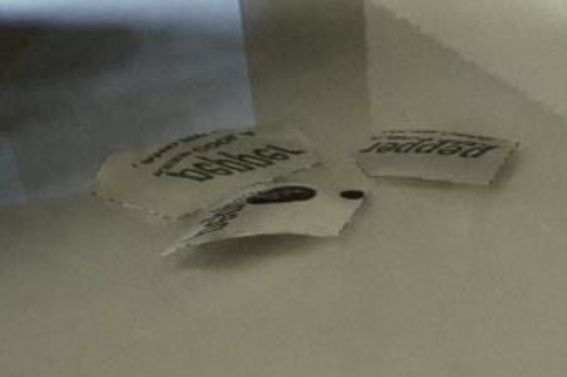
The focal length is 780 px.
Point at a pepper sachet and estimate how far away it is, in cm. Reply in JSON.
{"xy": [173, 188], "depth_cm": 12.7}
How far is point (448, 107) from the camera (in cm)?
16.4
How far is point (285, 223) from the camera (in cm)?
11.1
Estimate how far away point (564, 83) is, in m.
0.175
